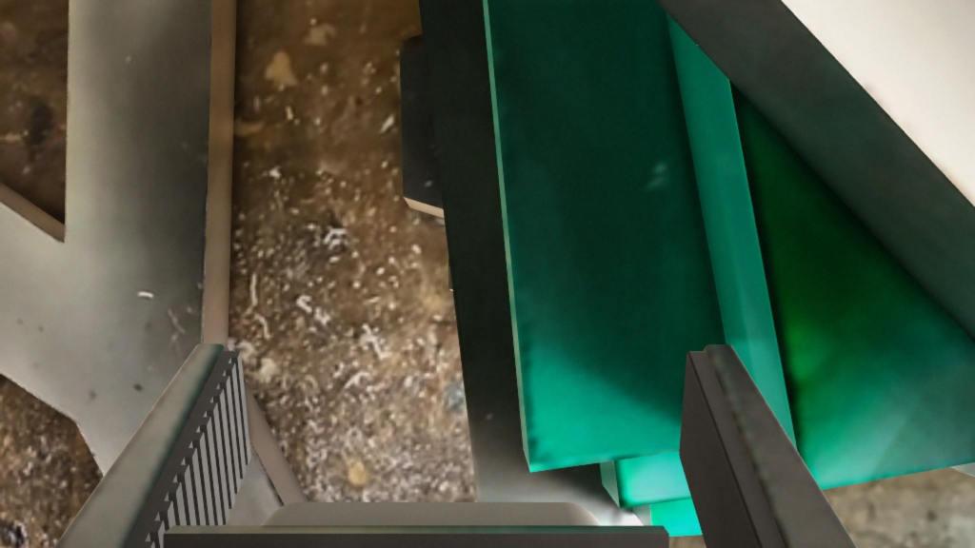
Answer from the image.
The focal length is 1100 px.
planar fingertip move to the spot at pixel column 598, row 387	3.2 cm to the right; 4.7 cm down.
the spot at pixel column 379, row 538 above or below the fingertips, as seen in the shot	Below.
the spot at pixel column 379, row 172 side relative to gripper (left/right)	Left.
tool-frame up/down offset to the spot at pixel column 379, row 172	9.0 cm down.
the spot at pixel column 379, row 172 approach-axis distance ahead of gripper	40.0 cm.
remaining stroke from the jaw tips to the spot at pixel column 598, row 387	7.9 cm.
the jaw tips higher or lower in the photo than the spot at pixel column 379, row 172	Lower.
